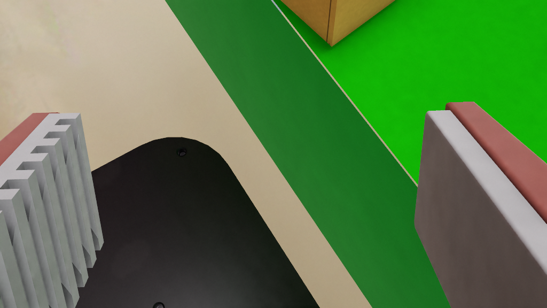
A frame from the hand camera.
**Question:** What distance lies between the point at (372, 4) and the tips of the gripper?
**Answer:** That's about 14.3 centimeters.

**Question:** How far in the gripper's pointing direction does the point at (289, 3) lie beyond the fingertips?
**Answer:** Roughly 14.5 centimeters ahead of the tips.

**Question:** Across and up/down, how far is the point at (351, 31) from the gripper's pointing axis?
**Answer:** Go 3.4 centimeters right and 1.3 centimeters down.

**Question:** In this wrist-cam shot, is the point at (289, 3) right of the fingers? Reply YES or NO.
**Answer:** YES

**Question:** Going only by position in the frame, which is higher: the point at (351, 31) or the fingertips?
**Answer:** In the frame, the point at (351, 31) appears higher than the fingertips.

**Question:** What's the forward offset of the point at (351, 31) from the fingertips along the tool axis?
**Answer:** Around 13.7 centimeters to go.

